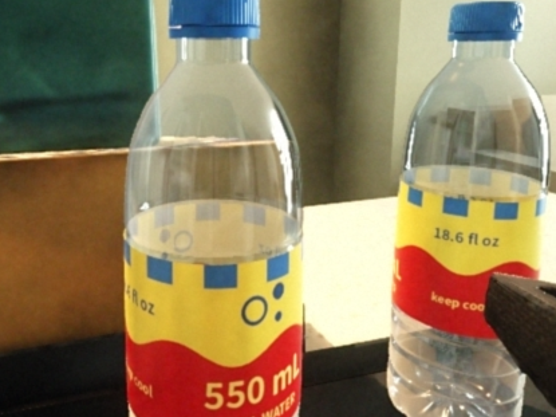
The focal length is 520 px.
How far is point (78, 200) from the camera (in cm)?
27.0
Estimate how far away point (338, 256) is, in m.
0.489
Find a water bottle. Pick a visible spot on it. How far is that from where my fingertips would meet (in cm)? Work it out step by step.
Where the fingertips would meet: pixel (234, 296), depth ≈ 10.4 cm
Water bottle: pixel (239, 205), depth ≈ 15.7 cm
Forward = object depth - fingertip depth = 15.7 - 10.4 = 5.3 cm
Right of the fingertips ≈ 0.4 cm
Down from the fingertips ≈ -1.2 cm
Distance = sqrt(forward^2 + right^2 + down^2) = sqrt(5.3^2 + 0.4^2 + (-1.2)^2) = 5.4 cm
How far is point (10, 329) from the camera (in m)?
0.262
